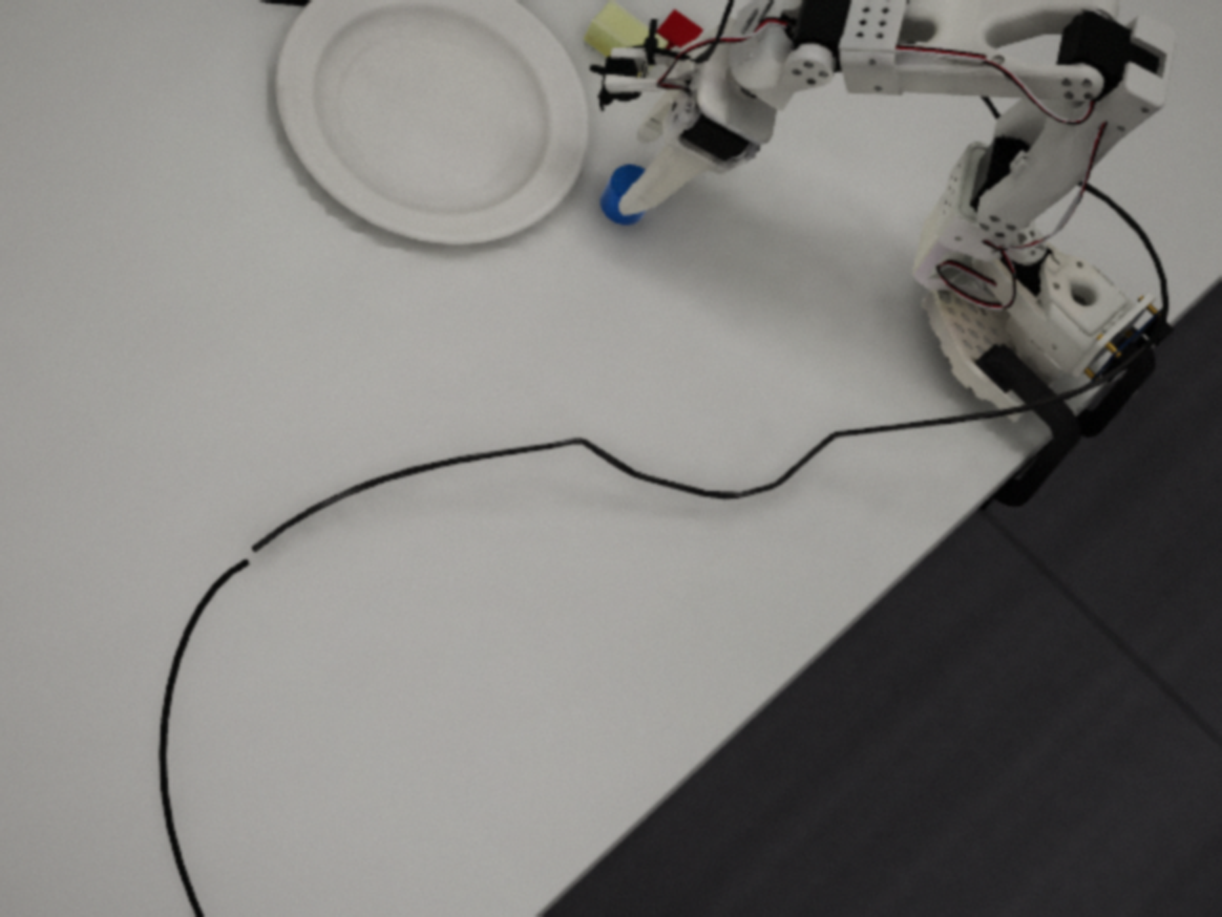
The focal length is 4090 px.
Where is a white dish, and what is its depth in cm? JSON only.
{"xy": [375, 104], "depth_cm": 219.0}
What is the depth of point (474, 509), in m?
2.096
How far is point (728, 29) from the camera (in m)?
2.118
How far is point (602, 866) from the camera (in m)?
2.831
